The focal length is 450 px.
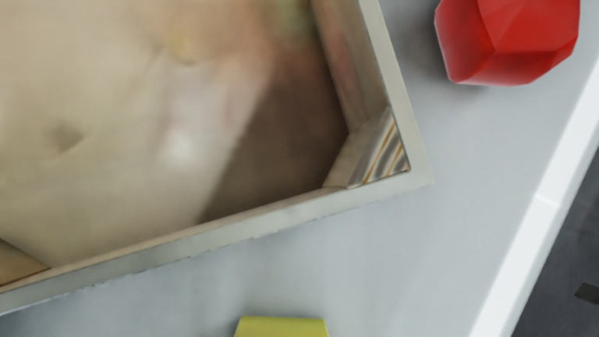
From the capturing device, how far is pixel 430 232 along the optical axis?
160 millimetres

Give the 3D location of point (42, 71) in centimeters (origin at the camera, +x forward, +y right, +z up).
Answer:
(15.3, -8.7, 3.3)

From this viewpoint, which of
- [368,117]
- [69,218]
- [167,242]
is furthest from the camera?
[69,218]

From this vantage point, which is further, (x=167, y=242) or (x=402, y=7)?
(x=402, y=7)

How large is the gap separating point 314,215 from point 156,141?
0.08 meters

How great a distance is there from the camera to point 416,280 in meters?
0.16

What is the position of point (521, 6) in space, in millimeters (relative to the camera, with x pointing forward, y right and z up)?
(124, 60, 44)

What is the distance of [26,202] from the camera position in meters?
0.15

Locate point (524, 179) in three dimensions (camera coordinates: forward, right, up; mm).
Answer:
(161, 80, -4)

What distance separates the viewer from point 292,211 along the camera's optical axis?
0.10 metres

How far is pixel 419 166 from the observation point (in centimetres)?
9.8

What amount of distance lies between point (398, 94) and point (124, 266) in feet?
0.23

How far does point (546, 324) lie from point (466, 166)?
1.06 metres

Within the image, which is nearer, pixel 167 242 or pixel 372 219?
pixel 167 242

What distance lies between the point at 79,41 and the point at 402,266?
13.5cm

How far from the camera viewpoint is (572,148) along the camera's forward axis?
162 mm

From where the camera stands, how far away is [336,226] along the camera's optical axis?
159 mm

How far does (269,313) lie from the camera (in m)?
0.16

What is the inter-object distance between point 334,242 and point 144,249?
3.07 inches

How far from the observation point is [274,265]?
15.8cm

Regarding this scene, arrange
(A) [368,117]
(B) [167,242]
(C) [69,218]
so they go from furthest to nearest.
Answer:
(C) [69,218] > (A) [368,117] > (B) [167,242]

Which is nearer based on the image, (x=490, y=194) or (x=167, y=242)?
(x=167, y=242)
